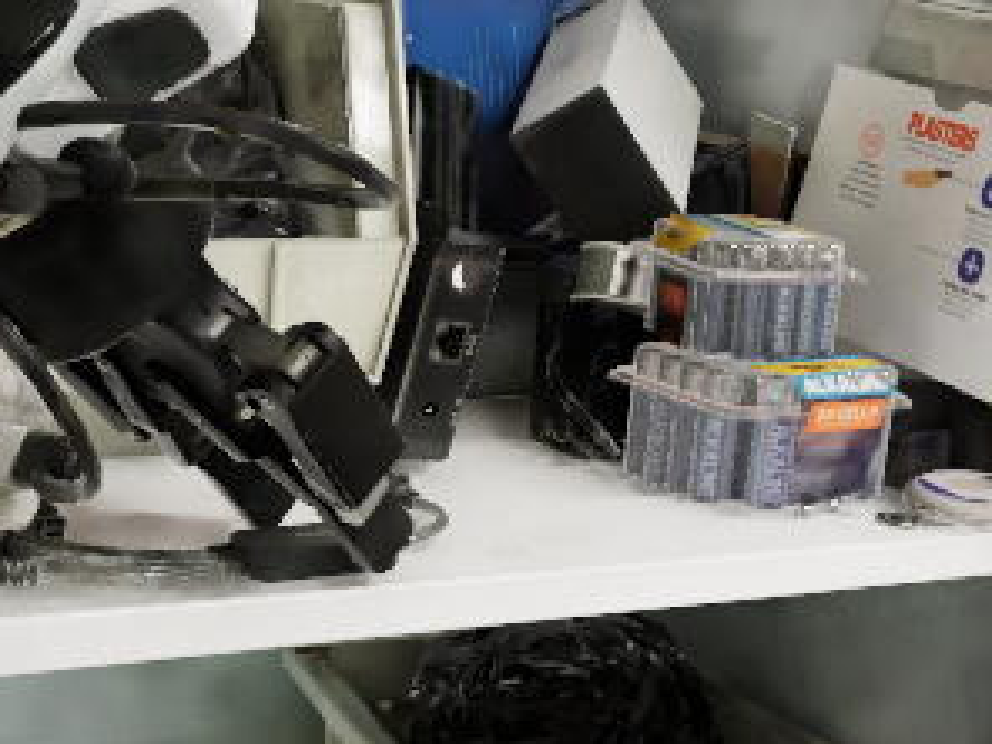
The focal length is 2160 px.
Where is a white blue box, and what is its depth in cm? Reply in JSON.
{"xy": [936, 246], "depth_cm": 80.7}
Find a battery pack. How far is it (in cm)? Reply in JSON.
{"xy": [762, 440], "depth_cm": 77.7}
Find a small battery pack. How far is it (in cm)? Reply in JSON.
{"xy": [765, 293], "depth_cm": 78.5}
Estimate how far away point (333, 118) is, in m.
0.799
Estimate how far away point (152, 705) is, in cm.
111.4
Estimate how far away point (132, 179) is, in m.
0.532
